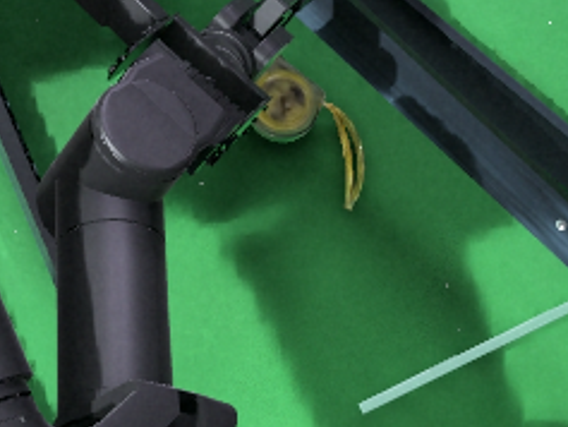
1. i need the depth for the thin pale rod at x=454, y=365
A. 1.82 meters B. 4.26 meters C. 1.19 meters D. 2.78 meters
A
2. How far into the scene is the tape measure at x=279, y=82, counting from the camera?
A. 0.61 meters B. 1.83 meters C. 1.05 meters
B
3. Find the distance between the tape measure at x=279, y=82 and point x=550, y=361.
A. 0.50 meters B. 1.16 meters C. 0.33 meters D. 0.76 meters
C
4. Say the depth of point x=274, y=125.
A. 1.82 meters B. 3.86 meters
A
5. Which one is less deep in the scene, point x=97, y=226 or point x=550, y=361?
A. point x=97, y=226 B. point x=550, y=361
A
